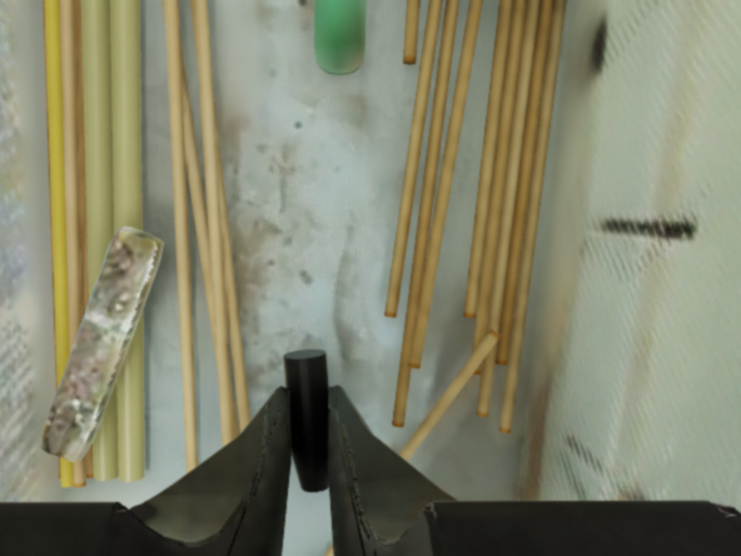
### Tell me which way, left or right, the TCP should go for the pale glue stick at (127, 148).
left

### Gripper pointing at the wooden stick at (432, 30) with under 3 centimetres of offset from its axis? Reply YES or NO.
NO

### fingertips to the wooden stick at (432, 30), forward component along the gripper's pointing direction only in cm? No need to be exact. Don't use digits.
seven centimetres

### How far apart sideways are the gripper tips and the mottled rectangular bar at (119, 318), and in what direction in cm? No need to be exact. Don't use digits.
left five centimetres

